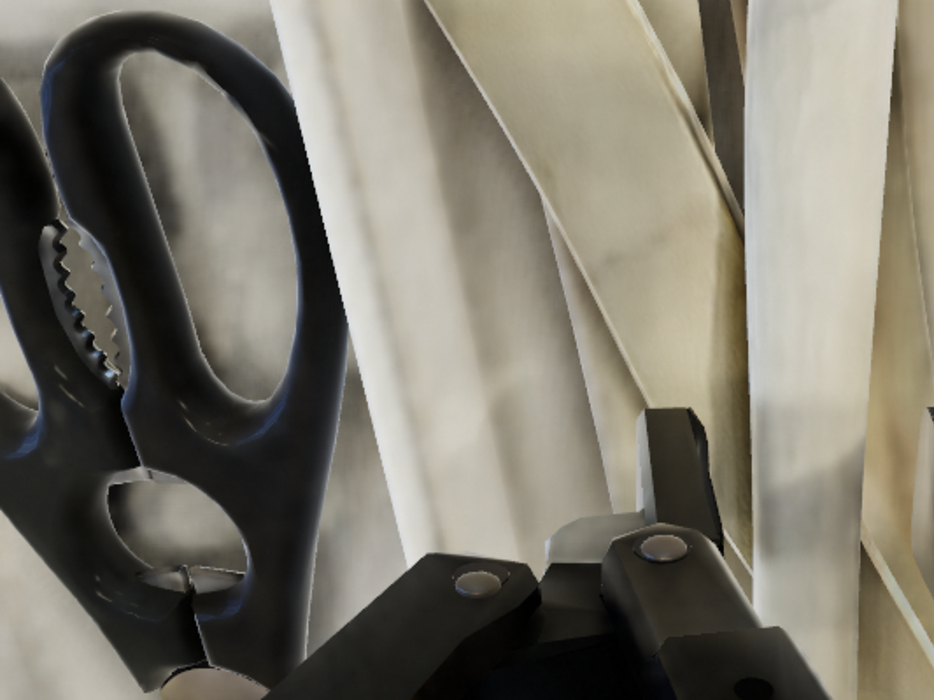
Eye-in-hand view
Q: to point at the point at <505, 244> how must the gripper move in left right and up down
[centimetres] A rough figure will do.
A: Left by 4 centimetres, up by 2 centimetres
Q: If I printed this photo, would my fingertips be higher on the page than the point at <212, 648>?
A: Yes
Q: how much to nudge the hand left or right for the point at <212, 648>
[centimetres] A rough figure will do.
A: Left by 9 centimetres
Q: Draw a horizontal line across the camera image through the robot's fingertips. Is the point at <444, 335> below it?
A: No
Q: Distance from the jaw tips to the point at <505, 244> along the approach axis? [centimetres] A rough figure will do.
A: 4 centimetres
